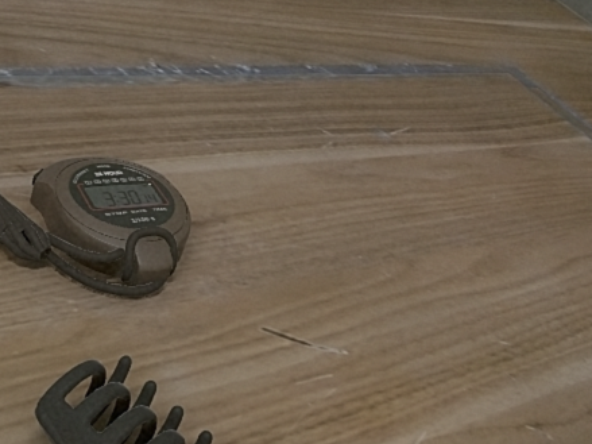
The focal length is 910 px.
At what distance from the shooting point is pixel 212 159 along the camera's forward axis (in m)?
0.461

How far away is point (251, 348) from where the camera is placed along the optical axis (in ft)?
1.183

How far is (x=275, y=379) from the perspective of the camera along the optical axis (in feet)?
1.153

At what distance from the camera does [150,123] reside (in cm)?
46.7

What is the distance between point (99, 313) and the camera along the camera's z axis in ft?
1.134

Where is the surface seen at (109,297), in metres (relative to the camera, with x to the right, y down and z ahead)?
(-0.073, 0.030, 0.355)

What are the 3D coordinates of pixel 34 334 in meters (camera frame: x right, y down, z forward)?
(-0.094, 0.040, 0.326)

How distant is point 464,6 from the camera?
0.816 meters

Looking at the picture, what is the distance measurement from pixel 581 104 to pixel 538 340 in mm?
341

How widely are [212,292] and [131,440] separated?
0.090 metres

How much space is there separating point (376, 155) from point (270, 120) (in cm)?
6.6

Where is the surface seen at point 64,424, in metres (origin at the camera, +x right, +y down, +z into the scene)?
(-0.069, 0.060, 0.268)

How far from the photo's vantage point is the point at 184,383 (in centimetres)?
33.3

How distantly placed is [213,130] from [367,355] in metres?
0.164

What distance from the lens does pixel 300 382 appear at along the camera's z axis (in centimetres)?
35.5

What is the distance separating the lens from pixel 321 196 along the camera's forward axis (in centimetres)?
47.1

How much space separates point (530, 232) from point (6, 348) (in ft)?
1.035
